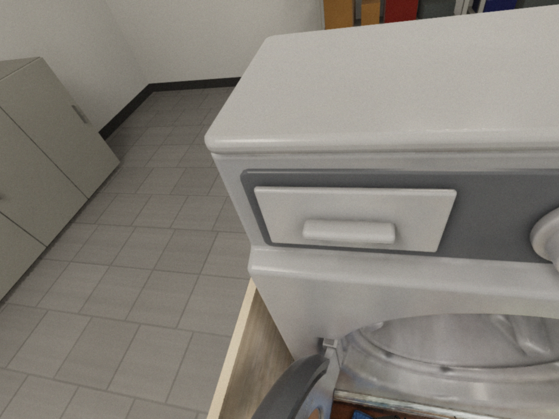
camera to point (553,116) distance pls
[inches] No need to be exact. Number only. 4
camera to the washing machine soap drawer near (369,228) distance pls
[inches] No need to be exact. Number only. 6
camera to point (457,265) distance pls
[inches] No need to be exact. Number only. 7
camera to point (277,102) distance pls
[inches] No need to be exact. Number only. 6
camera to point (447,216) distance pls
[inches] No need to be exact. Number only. 6
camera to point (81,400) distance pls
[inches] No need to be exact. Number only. 54
